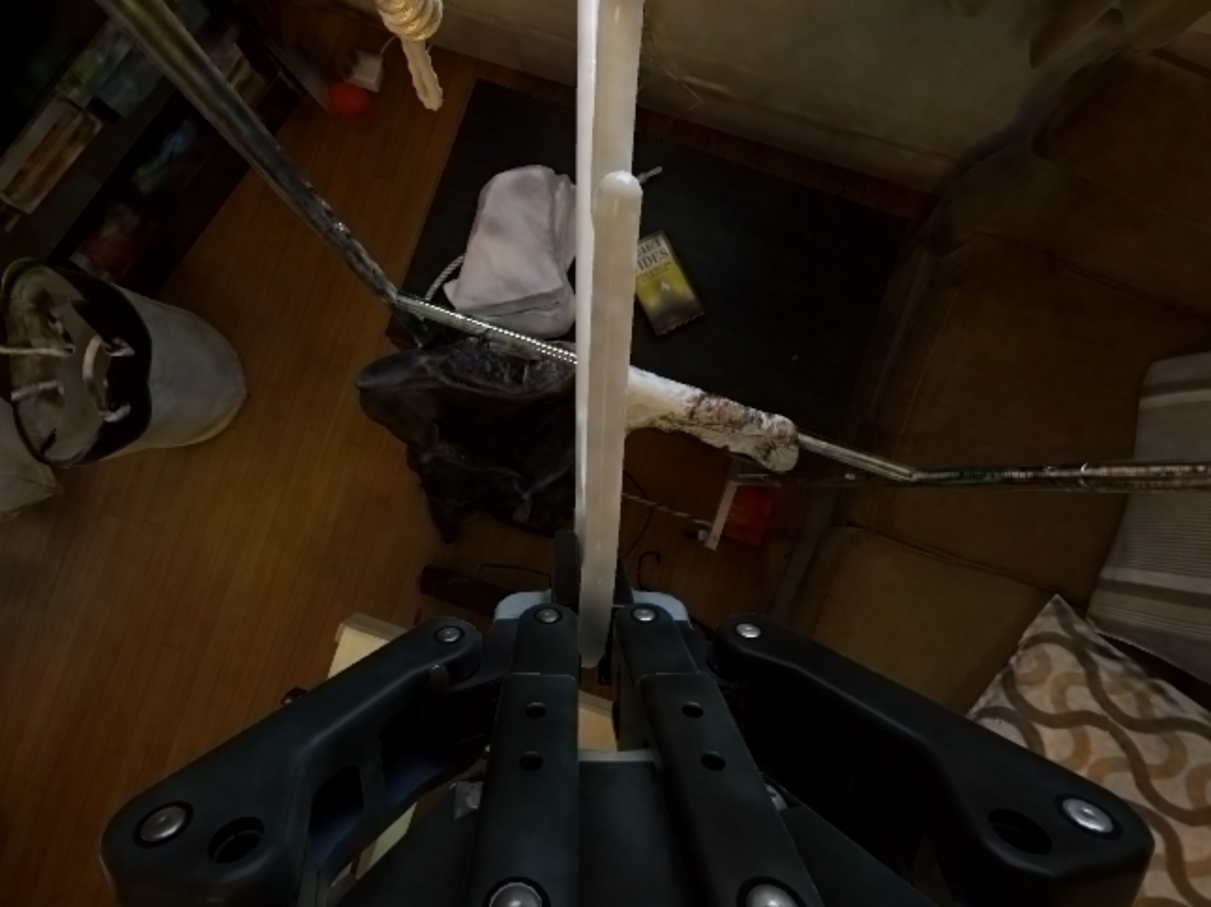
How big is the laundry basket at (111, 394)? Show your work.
Real size ≈ 39.0 cm
Edges: (98, 277), (133, 451)
Size in pixels = √((133 - 98)² + (451 - 277)²) = 177 px
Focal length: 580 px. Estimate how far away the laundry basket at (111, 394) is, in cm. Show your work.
Distance from the camera = focal length · real size / size in pixels = 580 · 39.0 / 177 = 127.8 cm
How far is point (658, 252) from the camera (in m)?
1.120
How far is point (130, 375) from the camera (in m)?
1.244
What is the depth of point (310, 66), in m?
1.506
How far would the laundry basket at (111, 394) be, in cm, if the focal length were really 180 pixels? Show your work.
Distance from the camera = focal length · real size / size in pixels = 180 · 39.0 / 177 = 39.7 cm
